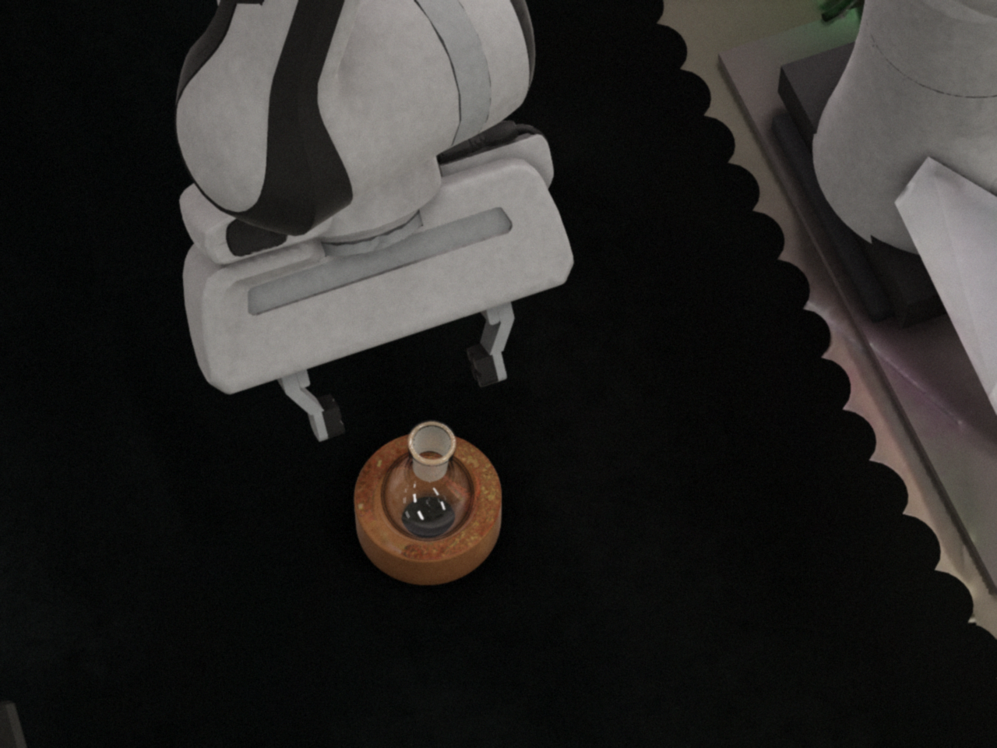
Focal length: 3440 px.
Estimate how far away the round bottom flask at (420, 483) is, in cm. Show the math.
Actual size ≈ 4.8 cm
Edge pixels: (380, 498), (465, 468)
Apparent size = √((465 − 380)² + (498 − 468)²) = 90 px
Depth = focal length × actual size / apparent size = 3440 × 4.8 / 90 = 183.5 cm
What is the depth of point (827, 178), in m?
1.916
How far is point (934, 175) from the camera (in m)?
1.835
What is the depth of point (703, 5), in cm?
203.5
